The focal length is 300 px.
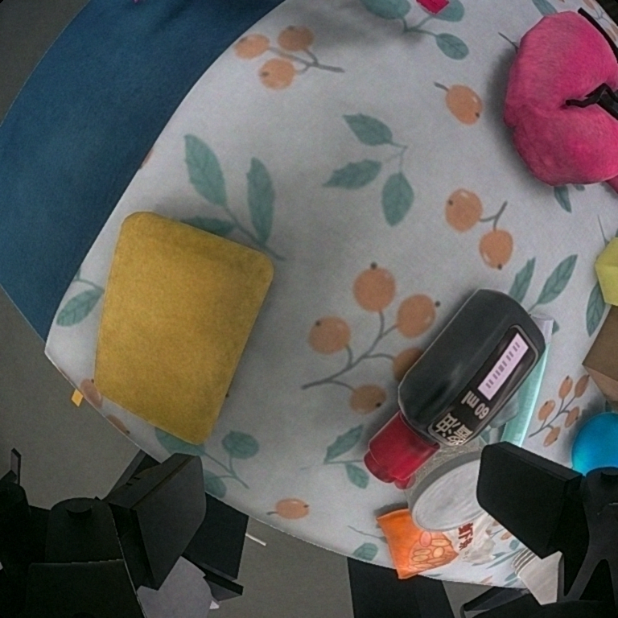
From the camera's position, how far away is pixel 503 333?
111 millimetres

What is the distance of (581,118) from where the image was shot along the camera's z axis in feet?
0.251

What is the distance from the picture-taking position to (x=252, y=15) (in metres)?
0.108

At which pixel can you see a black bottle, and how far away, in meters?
(447, 407), 0.117 meters

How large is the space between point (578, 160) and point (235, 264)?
166 mm

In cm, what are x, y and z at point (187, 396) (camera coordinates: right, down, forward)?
(-5.5, 3.9, 12.4)

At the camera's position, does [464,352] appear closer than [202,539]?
Yes

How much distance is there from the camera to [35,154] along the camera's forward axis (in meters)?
0.120

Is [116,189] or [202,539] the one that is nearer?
[116,189]

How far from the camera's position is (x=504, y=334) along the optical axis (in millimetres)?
111

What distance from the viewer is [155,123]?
0.401ft

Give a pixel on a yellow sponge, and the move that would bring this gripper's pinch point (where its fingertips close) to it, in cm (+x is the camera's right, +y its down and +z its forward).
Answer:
(150, 315), offset (-7.9, -5.0, 3.5)

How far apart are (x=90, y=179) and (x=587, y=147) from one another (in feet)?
0.845

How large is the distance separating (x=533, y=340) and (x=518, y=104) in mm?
115

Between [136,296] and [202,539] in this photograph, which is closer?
[136,296]

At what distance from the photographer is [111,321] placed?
0.380ft

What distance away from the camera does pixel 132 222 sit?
0.354ft

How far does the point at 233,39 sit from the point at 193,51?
0.023 meters

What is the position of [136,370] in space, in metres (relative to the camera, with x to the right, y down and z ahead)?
(-0.080, 0.029, 0.121)
